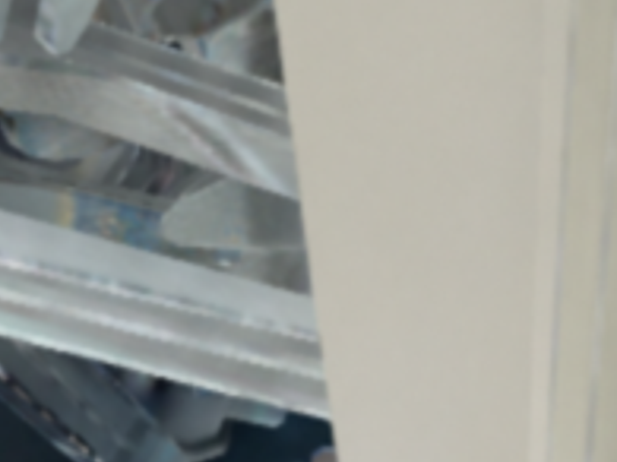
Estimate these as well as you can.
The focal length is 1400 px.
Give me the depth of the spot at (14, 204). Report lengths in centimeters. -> 26 cm.
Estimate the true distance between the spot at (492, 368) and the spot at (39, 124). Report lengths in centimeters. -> Roughly 17 cm.
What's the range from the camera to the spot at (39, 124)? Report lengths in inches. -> 9 in, roughly.
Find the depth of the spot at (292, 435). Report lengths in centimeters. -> I'd say 41 cm.
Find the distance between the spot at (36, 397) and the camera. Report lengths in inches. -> 11 in.
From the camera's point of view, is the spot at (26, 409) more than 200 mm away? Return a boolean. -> true
